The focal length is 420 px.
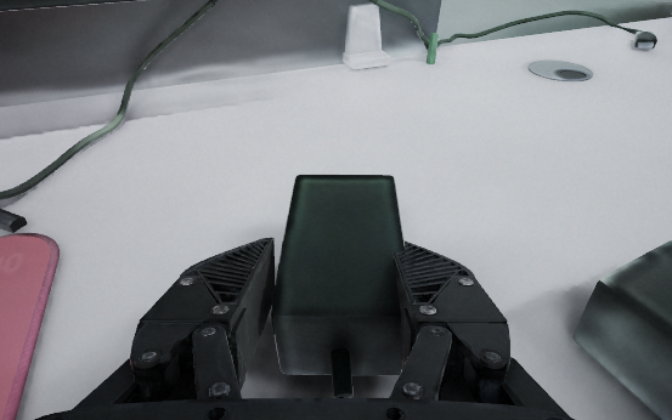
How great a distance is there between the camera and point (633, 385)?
15.5 centimetres

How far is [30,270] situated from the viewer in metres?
0.212

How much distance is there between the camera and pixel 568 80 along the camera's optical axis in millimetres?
421

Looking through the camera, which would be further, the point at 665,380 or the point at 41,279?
the point at 41,279

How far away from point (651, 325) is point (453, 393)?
0.298 feet

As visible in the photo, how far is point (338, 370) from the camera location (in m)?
0.140

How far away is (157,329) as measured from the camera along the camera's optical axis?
4.22 inches

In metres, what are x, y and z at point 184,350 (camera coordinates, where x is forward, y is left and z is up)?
(0.103, 0.037, -0.034)

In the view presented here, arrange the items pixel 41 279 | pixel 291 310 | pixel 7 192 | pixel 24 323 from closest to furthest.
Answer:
pixel 291 310 < pixel 24 323 < pixel 41 279 < pixel 7 192

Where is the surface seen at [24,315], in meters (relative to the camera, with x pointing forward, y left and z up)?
(0.189, 0.137, -0.047)

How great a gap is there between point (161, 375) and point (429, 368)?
5.9 cm

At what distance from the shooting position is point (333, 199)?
188mm

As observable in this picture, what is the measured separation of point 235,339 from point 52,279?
14.7 cm

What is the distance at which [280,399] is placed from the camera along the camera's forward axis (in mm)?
61

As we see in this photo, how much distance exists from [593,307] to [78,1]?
0.991 ft

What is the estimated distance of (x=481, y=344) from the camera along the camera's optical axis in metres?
0.100

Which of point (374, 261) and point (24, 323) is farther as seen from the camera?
point (24, 323)
